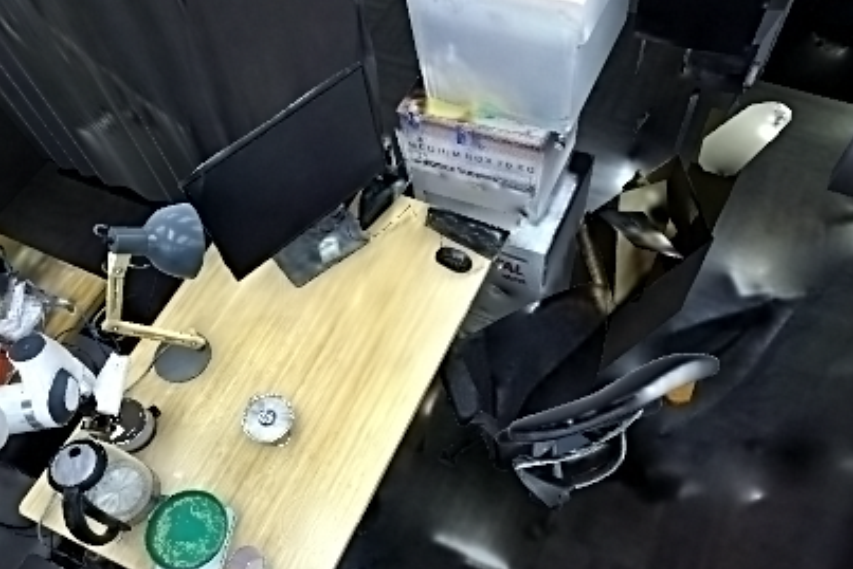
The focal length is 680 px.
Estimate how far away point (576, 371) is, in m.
2.040
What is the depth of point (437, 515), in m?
2.348
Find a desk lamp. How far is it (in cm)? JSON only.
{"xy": [172, 252], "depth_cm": 134.9}
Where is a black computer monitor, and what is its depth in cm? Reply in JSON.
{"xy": [263, 170], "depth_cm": 153.4}
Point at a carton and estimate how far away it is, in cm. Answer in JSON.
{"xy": [506, 176], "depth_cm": 194.5}
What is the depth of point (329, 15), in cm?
166.8
